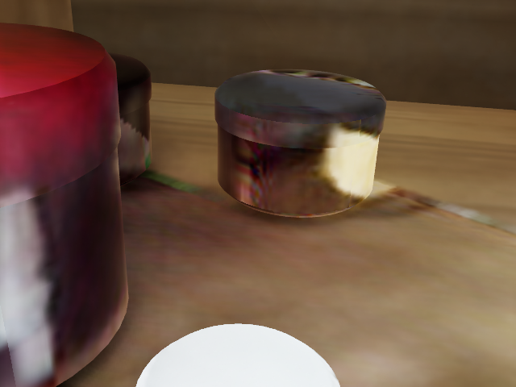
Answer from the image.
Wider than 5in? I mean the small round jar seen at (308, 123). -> No
